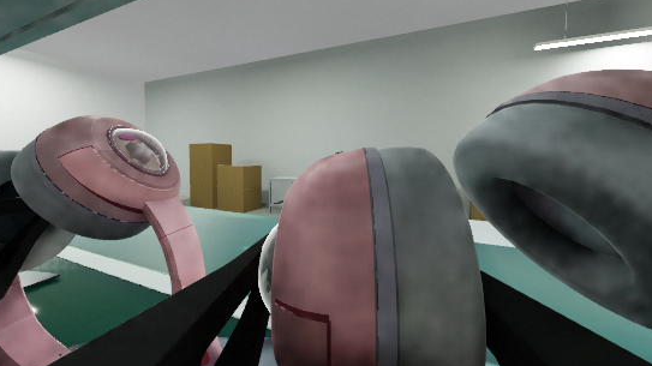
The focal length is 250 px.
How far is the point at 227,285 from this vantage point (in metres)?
0.069

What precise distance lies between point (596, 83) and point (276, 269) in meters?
0.107

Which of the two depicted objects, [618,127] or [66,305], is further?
[66,305]

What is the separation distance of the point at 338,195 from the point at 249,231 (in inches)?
29.95

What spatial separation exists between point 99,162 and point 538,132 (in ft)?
0.716

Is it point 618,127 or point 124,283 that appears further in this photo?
point 124,283

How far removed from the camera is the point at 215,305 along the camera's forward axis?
6.3 centimetres

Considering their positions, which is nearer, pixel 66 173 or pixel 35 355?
pixel 66 173

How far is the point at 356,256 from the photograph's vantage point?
57mm

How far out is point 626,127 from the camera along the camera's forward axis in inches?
2.38

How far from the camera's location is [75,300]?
40.1 centimetres

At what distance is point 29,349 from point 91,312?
0.199m

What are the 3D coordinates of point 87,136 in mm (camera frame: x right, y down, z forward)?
(-150, -30, 160)

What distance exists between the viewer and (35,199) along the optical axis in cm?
15.2

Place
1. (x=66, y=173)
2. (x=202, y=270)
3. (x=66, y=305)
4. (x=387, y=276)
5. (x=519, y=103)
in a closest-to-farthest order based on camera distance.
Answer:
(x=387, y=276) → (x=519, y=103) → (x=66, y=173) → (x=202, y=270) → (x=66, y=305)

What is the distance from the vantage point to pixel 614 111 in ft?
0.206

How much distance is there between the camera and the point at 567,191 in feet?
0.223

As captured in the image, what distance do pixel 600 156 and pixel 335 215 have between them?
6.7 centimetres

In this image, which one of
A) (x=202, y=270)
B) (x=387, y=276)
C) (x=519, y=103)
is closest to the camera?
(x=387, y=276)

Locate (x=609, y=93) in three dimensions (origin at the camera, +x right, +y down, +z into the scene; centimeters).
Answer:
(7.9, -2.5, 6.6)

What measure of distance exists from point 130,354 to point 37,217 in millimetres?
239

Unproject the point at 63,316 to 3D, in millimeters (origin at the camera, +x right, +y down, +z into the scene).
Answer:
(-361, 182, 362)

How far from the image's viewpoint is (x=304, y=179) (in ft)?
0.256
